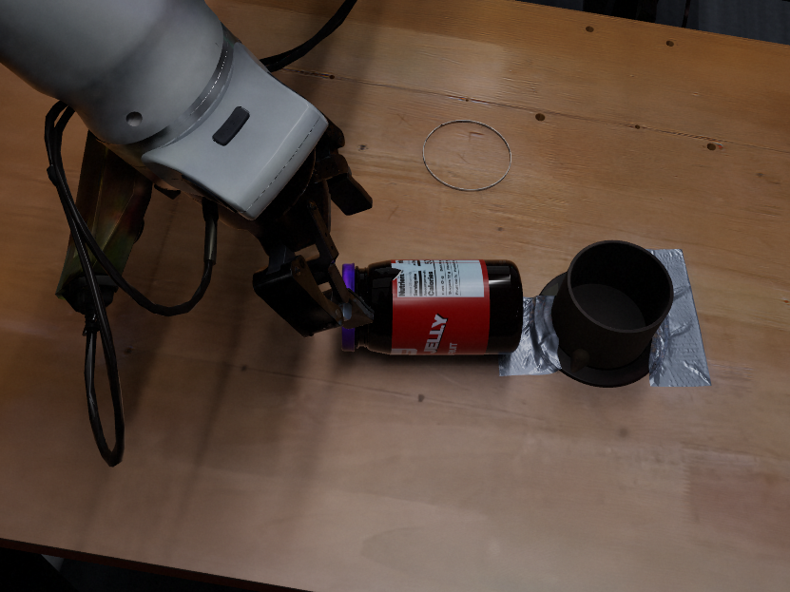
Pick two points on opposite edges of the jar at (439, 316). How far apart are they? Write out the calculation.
True size ≈ 7.0 cm
Opposite edges: (439, 259), (439, 354)
Apparent size = 354 − 259 = 95 px
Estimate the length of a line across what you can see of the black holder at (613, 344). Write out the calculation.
True size ≈ 11.3 cm
Opposite edges: (578, 381), (625, 241)
Apparent size = √((625 − 578)² + (381 − 241)²) = 148 px
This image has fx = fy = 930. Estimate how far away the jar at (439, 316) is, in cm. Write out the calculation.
Depth = focal length × true size / apparent size = 930 × 7.0 / 95 = 68.5 cm
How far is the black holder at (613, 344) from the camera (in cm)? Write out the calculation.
Depth = focal length × true size / apparent size = 930 × 11.3 / 148 = 71.0 cm
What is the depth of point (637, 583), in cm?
63.1
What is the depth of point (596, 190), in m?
0.812
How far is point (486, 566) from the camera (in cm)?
63.0
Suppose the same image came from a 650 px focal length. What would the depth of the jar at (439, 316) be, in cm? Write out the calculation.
Depth = focal length × true size / apparent size = 650 × 7.0 / 95 = 47.9 cm
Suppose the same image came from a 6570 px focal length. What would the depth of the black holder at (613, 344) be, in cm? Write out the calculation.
Depth = focal length × true size / apparent size = 6570 × 11.3 / 148 = 501.6 cm
